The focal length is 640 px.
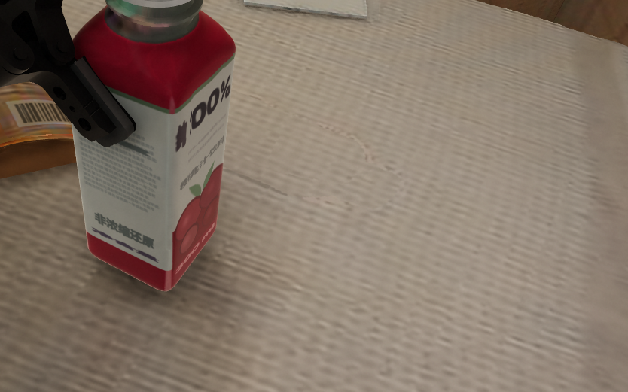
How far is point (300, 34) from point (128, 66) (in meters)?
0.35

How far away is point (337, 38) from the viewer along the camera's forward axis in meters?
0.60

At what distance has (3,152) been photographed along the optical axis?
0.41 m

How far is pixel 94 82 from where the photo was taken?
26.0 cm

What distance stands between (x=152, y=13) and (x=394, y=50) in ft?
1.26

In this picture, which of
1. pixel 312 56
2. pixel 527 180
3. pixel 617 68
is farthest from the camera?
pixel 617 68

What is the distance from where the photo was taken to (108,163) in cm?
29.9

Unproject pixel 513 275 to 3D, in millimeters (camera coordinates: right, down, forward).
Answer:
(134, 53, 435)

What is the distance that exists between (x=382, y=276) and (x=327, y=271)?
3.6cm

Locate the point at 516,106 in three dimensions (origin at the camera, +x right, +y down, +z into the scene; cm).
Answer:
(17.8, -7.9, 57.2)

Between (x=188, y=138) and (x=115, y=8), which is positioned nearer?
(x=115, y=8)

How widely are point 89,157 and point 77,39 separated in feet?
0.20

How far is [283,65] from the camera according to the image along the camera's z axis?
1.810ft

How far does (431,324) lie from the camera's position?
394mm

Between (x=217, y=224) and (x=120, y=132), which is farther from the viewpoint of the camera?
(x=217, y=224)

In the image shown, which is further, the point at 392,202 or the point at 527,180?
the point at 527,180

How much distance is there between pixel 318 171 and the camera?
468 millimetres

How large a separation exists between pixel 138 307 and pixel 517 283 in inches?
9.72

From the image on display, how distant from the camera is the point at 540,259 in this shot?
1.473 ft

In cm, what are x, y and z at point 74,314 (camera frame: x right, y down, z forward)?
(-13.5, 6.7, 35.2)

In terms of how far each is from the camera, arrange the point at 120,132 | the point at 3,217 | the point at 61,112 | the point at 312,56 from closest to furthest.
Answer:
the point at 120,132
the point at 3,217
the point at 61,112
the point at 312,56

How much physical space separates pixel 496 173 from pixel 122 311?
30.3cm

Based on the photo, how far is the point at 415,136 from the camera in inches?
20.37
